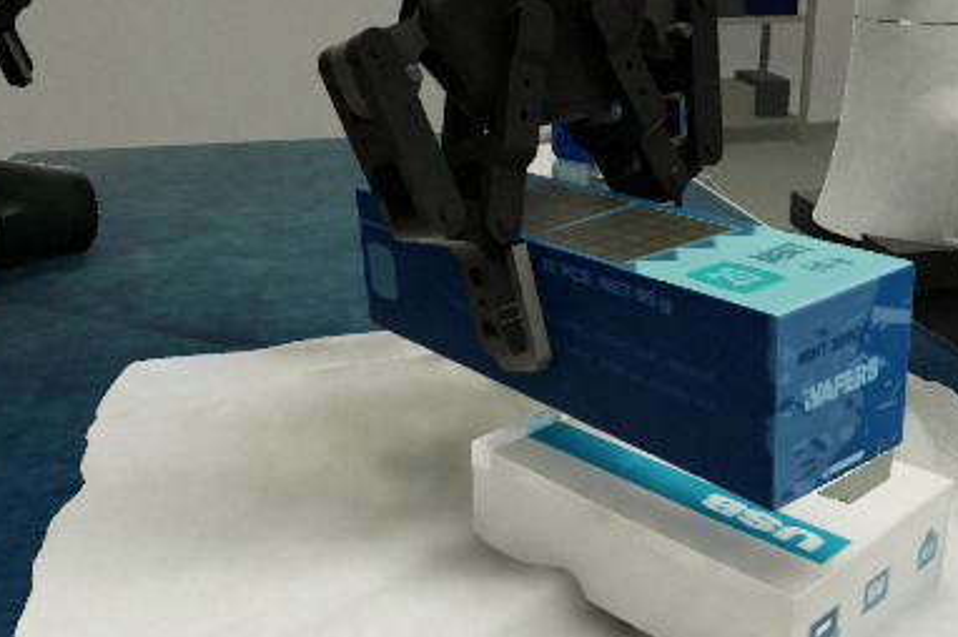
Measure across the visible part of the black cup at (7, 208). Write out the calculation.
Real size ≈ 7.2 cm
Endpoints: (7, 160), (7, 270)
Size in the image = 270 - 160 = 110 px
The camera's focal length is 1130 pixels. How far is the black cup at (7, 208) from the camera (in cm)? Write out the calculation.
Depth = focal length · real size / size in the image = 1130 · 7.2 / 110 = 74.0 cm
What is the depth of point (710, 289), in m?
0.274
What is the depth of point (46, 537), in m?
0.426
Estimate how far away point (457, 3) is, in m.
0.312
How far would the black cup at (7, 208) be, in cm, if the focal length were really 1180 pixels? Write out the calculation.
Depth = focal length · real size / size in the image = 1180 · 7.2 / 110 = 77.2 cm
